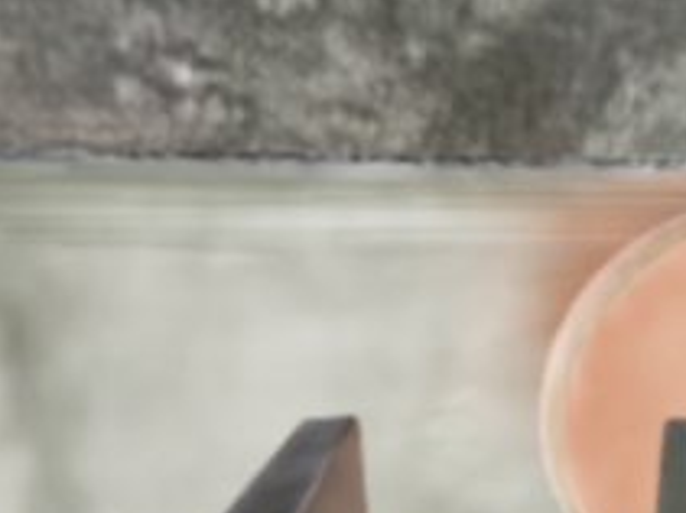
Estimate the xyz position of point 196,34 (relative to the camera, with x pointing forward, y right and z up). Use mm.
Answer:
(124, -21, 34)

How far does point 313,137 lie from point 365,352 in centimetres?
16.7

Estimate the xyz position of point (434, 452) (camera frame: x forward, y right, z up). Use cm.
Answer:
(28.2, 4.2, -9.2)

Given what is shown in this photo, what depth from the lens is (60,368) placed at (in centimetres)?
28.9

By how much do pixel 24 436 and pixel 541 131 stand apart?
0.26 m

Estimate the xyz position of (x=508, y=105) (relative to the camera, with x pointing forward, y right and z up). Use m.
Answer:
(0.119, 0.031, 0.027)

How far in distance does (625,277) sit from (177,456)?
0.21 m

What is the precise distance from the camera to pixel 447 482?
0.930 ft

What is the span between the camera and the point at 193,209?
0.27 m

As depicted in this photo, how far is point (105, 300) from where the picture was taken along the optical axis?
28.3 cm

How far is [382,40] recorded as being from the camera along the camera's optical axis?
121mm

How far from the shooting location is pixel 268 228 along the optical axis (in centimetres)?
27.2

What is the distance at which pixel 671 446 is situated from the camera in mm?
64

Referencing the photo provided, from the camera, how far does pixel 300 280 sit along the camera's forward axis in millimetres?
274

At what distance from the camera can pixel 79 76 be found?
12.7 cm
